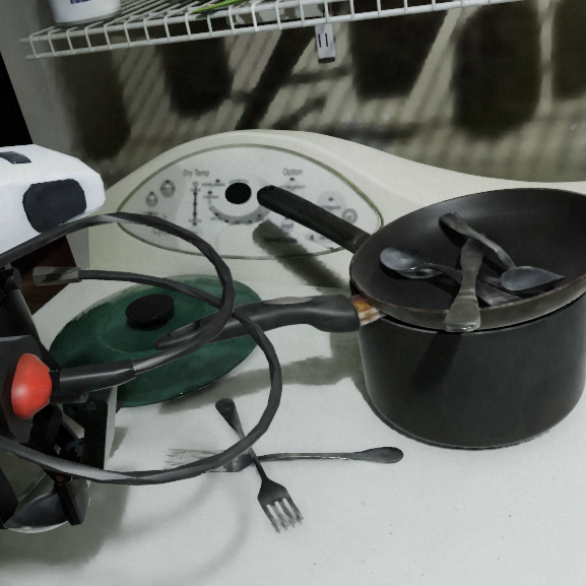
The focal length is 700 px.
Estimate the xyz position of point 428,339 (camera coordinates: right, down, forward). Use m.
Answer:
(0.095, 0.033, 0.501)

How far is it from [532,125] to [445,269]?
1.760 ft

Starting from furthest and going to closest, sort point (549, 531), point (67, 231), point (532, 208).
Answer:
1. point (532, 208)
2. point (549, 531)
3. point (67, 231)

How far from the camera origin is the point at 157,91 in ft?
3.756

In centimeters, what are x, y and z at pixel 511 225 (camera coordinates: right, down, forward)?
(18.8, -5.8, 61.4)

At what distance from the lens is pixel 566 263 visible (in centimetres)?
54.2

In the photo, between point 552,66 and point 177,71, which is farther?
point 177,71

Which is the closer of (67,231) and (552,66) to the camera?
(67,231)

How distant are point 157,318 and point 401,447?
0.293 metres

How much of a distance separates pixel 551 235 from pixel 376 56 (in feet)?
1.702

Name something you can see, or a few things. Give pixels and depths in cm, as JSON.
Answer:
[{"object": "table knife", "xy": [467, 305], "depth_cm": 44.6}]

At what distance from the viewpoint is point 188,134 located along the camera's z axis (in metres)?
1.167

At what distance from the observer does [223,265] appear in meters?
0.298

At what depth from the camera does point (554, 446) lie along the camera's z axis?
55.0 centimetres

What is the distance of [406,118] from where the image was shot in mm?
1035

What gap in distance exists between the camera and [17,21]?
45.71 inches

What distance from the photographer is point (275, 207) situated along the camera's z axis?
2.303ft

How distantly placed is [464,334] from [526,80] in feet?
1.959
